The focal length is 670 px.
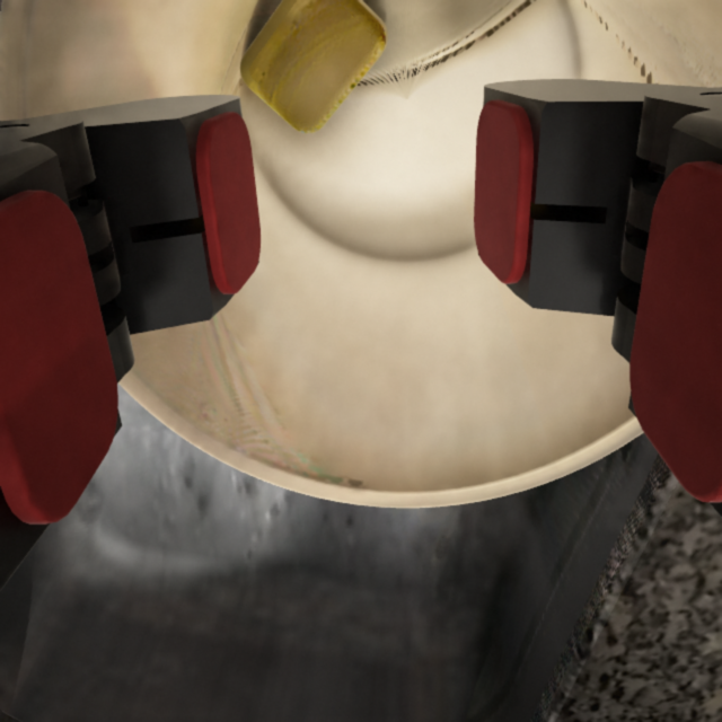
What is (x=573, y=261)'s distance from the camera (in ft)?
0.405

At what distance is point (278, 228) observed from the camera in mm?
302

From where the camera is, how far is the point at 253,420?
0.660ft

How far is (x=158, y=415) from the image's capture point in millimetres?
184

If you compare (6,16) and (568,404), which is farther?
(568,404)

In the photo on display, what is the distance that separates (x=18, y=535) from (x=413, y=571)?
15.40 inches

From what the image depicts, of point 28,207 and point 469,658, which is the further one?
point 469,658

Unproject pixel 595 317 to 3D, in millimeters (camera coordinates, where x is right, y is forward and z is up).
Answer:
(75, 213, 14)

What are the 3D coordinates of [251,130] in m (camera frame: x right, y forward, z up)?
(-0.051, 0.310, 0.107)

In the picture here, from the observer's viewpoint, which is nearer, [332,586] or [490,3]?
[490,3]

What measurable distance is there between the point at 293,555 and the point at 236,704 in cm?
9.2

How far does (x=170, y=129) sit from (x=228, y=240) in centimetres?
2.4

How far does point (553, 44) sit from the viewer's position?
0.934ft

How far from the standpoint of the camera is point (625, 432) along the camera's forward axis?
0.577ft

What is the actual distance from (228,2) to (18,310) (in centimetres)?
22.1

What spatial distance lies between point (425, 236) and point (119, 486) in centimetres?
24.9

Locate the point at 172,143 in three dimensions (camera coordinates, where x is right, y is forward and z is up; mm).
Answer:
(-33, 117, 38)

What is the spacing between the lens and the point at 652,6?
191 millimetres

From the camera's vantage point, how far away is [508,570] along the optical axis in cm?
40.0

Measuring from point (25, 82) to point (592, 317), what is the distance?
16.9 centimetres

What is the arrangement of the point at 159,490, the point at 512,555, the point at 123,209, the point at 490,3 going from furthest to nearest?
the point at 159,490 → the point at 512,555 → the point at 490,3 → the point at 123,209

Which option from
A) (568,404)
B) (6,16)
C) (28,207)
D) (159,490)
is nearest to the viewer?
(28,207)

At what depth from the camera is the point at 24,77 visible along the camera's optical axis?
0.145 metres
